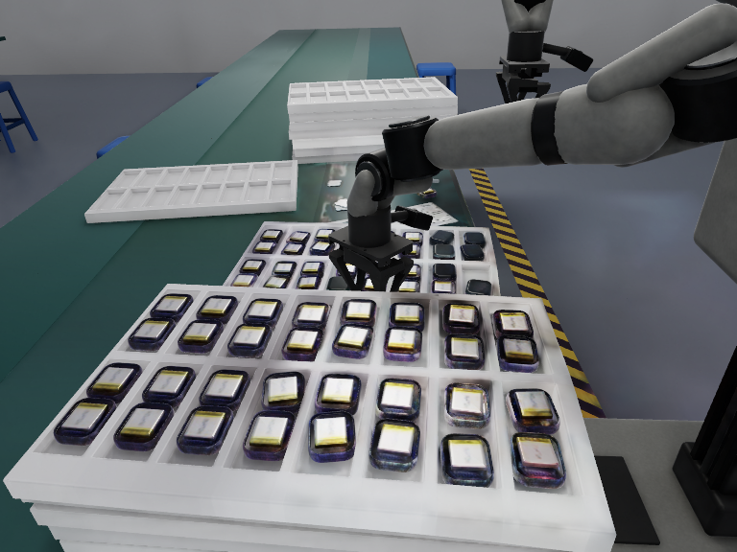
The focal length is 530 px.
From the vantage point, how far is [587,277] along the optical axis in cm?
216.3

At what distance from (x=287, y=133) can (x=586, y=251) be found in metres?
1.448

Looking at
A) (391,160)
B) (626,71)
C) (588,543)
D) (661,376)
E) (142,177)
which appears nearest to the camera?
(588,543)

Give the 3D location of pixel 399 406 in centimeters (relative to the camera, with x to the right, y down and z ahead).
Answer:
(2.7, 11.4, 45.8)

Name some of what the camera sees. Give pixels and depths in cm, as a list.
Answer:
- open casing [416,319]: 56.7 cm
- white tray [164,182]: 129.8 cm

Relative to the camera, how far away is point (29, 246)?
1039 millimetres

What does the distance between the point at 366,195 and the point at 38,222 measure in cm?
87.6

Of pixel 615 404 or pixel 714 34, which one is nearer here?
pixel 714 34

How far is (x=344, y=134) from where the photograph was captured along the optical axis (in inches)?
55.20

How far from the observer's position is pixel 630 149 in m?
0.422

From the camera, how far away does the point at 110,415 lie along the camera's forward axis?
0.462 metres

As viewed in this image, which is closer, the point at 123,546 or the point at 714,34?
the point at 714,34

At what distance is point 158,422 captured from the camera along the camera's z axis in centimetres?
45.0

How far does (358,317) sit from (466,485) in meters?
0.228

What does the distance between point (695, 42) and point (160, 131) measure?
1.673m

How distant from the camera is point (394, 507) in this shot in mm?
373

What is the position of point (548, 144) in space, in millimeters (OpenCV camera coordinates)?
(158, -116, 460)

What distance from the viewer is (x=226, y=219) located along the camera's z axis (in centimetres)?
112.8
